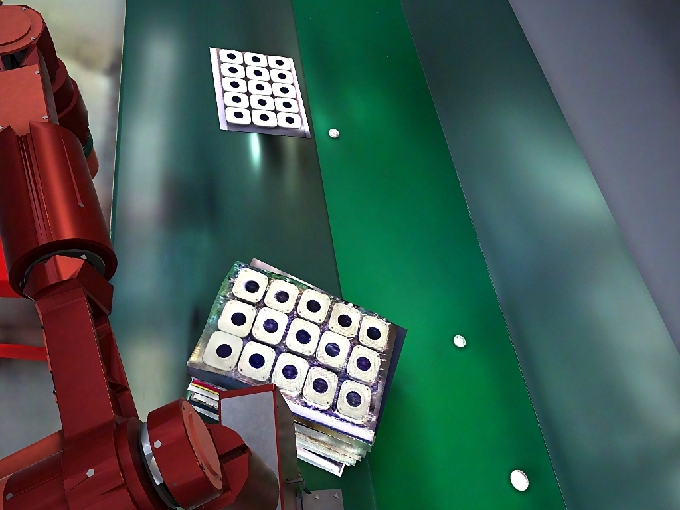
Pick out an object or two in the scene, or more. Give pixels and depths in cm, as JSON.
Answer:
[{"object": "rectangular sheet", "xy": [265, 325], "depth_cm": 71.9}]

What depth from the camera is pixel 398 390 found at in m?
0.898

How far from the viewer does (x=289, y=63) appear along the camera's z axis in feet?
4.005

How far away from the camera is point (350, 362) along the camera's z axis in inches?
28.54

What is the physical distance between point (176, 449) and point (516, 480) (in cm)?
72.3

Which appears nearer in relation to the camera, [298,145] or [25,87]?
[25,87]

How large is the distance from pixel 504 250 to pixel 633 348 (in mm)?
289

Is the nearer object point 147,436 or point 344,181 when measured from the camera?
point 147,436

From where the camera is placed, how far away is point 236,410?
17.55 inches

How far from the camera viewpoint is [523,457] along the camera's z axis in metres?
0.898

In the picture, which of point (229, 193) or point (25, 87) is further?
point (229, 193)

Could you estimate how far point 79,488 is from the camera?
26.2cm

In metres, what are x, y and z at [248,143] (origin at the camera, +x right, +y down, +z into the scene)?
(-0.166, -0.200, 1.080)

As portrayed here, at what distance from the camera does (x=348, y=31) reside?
1368mm

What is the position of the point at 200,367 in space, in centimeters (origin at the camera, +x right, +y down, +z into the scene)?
(-15.7, 12.7, 67.5)

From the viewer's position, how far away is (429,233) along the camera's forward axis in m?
1.095

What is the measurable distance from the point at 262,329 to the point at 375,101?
2.296 feet

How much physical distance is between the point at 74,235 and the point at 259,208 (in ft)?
2.202
